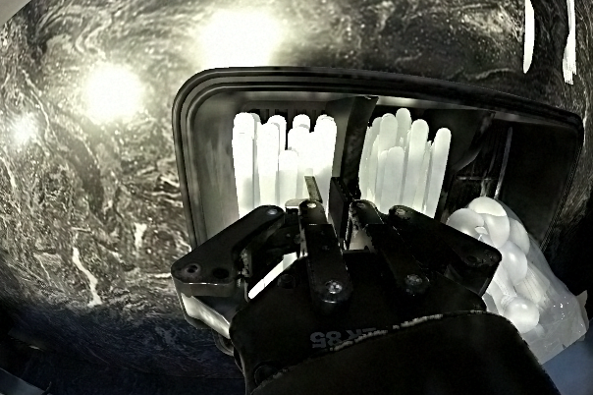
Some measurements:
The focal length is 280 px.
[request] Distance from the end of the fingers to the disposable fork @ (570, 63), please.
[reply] The disposable fork @ (570, 63) sits 33 centimetres from the gripper's fingertips.
